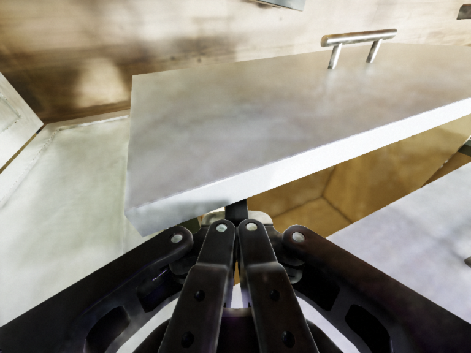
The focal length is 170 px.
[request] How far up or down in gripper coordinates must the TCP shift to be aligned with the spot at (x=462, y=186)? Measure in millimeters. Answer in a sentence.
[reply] The TCP, moving up or down in the end effector's frame to center on the spot at (x=462, y=186), needs to go 57 millimeters down.
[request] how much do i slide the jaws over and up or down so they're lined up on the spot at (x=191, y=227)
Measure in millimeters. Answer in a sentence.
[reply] Before approaching the spot at (x=191, y=227), the arm must first move 62 millimeters left and 104 millimeters down.
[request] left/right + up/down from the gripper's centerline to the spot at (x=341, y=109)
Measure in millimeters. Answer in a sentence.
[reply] Aligning the claw with the spot at (x=341, y=109) in the end effector's frame takes 82 millimeters right and 53 millimeters up.
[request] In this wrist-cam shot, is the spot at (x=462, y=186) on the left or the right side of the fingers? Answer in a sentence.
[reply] Compared with the jaws, the spot at (x=462, y=186) is off to the right.
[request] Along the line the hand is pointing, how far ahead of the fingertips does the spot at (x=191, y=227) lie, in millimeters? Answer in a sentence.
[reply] Ignoring sideways offset, the spot at (x=191, y=227) is ahead of the fingertips along the gripper's axis by 81 millimeters.
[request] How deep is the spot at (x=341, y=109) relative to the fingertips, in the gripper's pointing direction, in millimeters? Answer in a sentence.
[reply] Looking down the gripper's axis, the fingertips are behind the spot at (x=341, y=109) by 40 millimeters.
